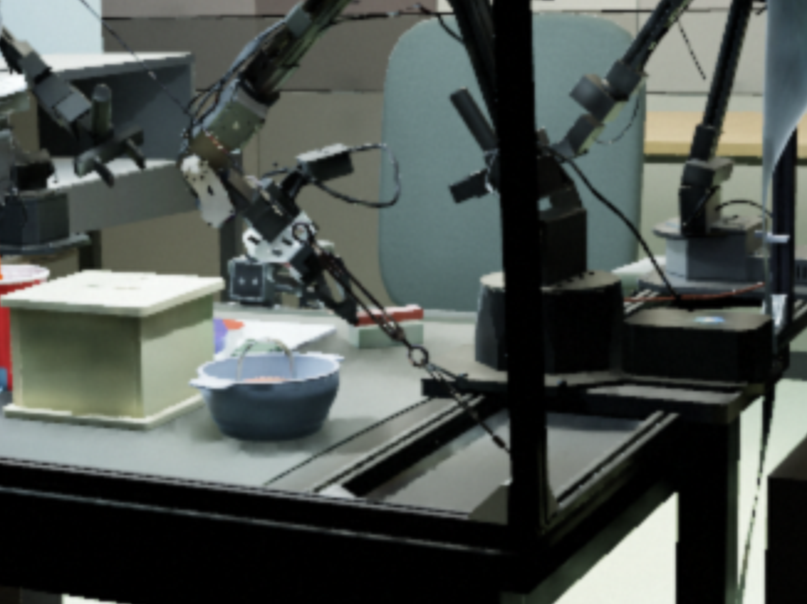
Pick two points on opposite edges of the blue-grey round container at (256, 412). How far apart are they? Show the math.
Real span ≈ 11.1 cm
Opposite edges: (203, 398), (336, 398)
Span in pixels = 336 - 203 = 133 px
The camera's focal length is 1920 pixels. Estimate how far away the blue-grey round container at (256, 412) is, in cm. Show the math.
Distance from the camera = focal length · real span / span in pixels = 1920 · 11.1 / 133 = 160.2 cm
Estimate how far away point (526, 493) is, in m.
1.285
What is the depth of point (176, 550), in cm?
144.7
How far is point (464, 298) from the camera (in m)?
3.083
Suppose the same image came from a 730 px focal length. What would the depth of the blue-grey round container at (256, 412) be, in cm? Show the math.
Distance from the camera = focal length · real span / span in pixels = 730 · 11.1 / 133 = 60.9 cm
